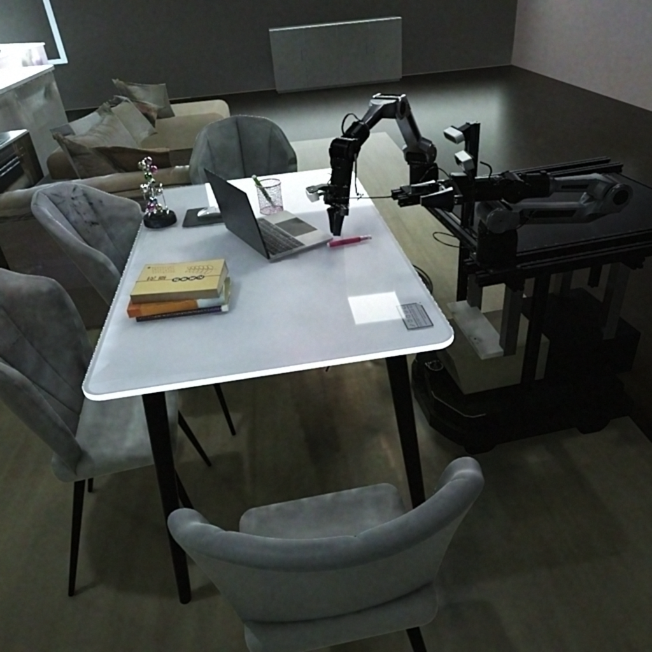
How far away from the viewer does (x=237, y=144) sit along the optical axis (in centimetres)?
241.9

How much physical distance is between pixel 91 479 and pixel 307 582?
140.9cm

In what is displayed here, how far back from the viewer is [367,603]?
0.903 m

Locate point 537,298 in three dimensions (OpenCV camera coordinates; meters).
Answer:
(0.593, -0.076, 1.543)

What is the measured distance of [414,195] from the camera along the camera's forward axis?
72.53 inches

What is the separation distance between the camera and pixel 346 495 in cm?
117.0

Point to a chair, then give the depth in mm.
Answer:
(357,545), 563 mm

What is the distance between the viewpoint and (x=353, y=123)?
1.450m

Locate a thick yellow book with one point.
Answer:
(182, 281)

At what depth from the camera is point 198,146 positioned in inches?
91.76

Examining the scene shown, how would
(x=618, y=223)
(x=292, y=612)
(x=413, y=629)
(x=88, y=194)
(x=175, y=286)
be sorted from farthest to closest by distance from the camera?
(x=88, y=194)
(x=618, y=223)
(x=175, y=286)
(x=413, y=629)
(x=292, y=612)

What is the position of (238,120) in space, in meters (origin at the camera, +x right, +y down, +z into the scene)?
(-0.383, -0.898, 2.410)

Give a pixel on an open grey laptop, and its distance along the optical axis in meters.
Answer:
(233, 202), 1.496 meters

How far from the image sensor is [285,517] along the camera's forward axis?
3.716ft

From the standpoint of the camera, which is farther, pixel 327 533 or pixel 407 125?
pixel 407 125

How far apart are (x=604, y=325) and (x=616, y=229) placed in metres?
0.342

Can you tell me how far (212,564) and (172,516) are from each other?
0.136 meters

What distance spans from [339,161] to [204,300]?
1.676ft

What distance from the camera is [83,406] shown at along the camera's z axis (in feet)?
4.884

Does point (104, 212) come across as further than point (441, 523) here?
Yes
